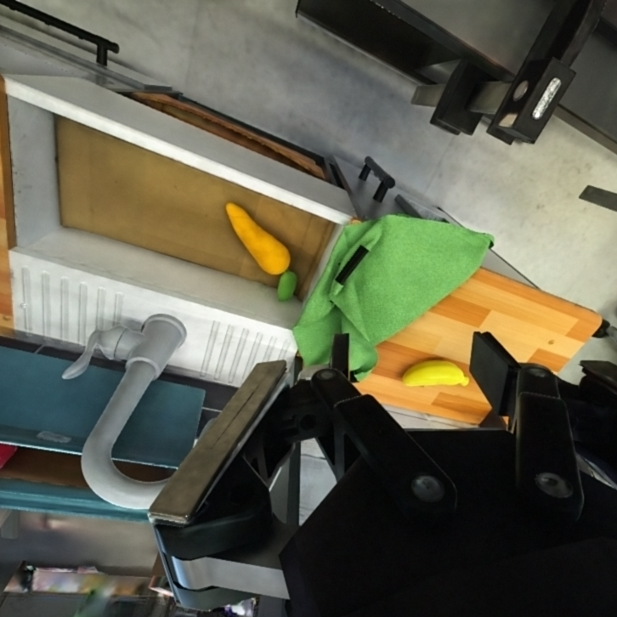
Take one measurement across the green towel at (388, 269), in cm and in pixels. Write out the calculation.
Actual size ≈ 23.8 cm
Edges: (300, 355), (438, 221)
Size in the image = √((438 − 300)² + (355 − 221)²) = 192 px
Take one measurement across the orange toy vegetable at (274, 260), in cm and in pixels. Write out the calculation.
Actual size ≈ 13.3 cm
Edges: (240, 207), (293, 291)
Size in the image = √((293 − 240)² + (291 − 207)²) = 99 px
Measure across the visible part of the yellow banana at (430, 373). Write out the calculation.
Actual size ≈ 7.8 cm
Edges: (405, 373), (462, 373)
Size in the image = 462 − 405 = 57 px
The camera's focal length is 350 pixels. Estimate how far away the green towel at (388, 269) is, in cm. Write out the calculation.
Distance from the camera = focal length × actual size / size in the image = 350 × 23.8 / 192 = 43.4 cm
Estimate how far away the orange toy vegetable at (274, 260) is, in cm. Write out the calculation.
Distance from the camera = focal length × actual size / size in the image = 350 × 13.3 / 99 = 47.0 cm
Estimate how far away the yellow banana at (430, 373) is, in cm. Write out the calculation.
Distance from the camera = focal length × actual size / size in the image = 350 × 7.8 / 57 = 47.9 cm
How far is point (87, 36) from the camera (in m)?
0.581
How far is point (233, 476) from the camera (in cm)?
8.1
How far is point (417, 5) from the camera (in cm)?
18.9
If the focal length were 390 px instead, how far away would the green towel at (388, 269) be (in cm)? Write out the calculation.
Distance from the camera = focal length × actual size / size in the image = 390 × 23.8 / 192 = 48.3 cm
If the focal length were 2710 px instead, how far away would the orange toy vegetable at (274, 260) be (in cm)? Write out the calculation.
Distance from the camera = focal length × actual size / size in the image = 2710 × 13.3 / 99 = 364.1 cm
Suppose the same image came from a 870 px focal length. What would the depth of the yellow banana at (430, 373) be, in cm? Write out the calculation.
Distance from the camera = focal length × actual size / size in the image = 870 × 7.8 / 57 = 119.1 cm
